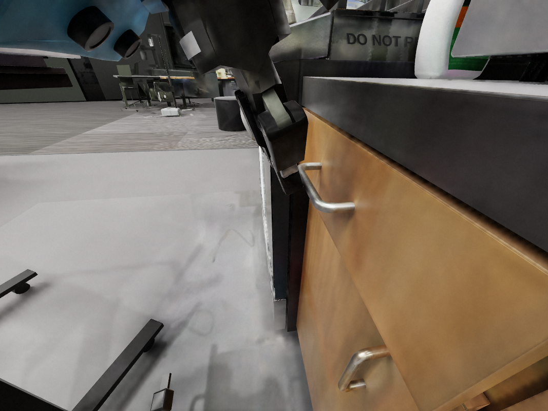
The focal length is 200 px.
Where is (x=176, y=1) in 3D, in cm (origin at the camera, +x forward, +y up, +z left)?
(11.2, 11.0, 5.1)

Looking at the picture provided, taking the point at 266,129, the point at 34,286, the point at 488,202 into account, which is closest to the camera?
the point at 488,202

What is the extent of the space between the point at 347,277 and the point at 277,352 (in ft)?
2.128

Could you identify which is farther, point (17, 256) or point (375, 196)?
point (17, 256)

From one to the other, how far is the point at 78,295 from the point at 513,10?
1.465 meters

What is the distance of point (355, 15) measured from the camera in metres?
0.284

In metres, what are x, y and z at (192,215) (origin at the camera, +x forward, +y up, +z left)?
(1.461, -0.068, 0.561)

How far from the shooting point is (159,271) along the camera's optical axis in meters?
1.058

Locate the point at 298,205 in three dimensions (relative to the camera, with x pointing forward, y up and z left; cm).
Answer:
(45.5, -0.1, -5.9)

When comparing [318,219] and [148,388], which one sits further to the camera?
[148,388]

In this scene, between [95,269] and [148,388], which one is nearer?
[148,388]

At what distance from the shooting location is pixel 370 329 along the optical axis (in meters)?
0.217

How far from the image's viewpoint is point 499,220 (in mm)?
68

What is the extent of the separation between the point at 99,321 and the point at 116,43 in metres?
1.087

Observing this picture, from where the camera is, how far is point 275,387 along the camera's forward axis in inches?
25.78

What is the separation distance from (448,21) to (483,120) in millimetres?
305

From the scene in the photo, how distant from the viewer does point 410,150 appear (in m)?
0.107

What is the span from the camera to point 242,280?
998 millimetres

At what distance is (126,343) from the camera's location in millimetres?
782

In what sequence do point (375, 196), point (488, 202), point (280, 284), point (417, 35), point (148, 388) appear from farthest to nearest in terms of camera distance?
point (148, 388) → point (280, 284) → point (417, 35) → point (375, 196) → point (488, 202)

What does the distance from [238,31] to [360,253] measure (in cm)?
17.6

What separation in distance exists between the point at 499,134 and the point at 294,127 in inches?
3.53

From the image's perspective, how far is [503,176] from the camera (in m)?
0.066
